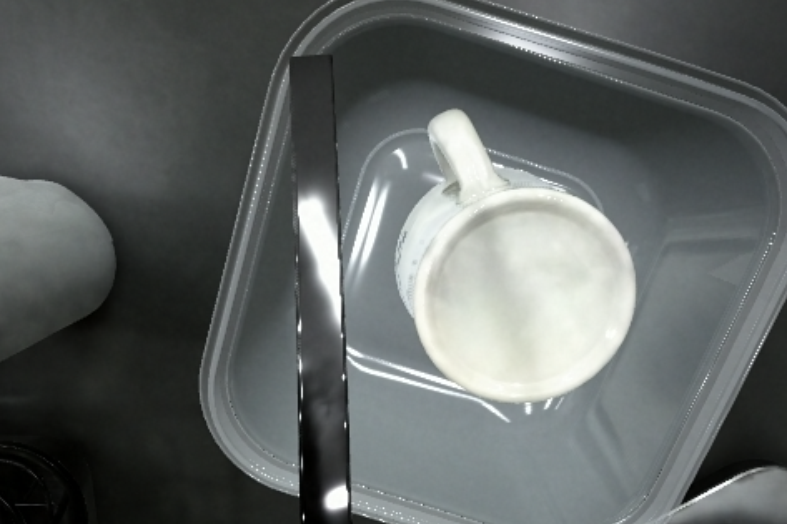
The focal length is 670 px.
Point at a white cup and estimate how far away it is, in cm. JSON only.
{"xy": [556, 280], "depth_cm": 22.2}
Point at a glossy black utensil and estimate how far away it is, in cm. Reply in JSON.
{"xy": [315, 511], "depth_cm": 12.8}
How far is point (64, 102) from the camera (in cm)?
30.0
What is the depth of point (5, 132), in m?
0.31
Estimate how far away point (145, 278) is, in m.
0.32
